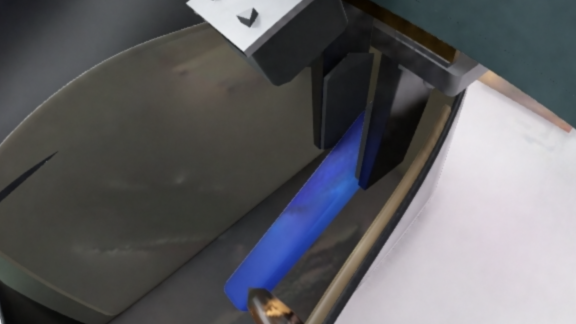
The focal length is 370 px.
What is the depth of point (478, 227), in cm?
23.4
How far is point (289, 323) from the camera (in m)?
0.098
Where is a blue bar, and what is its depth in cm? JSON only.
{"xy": [309, 225], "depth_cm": 15.5}
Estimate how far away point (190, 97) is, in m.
0.150
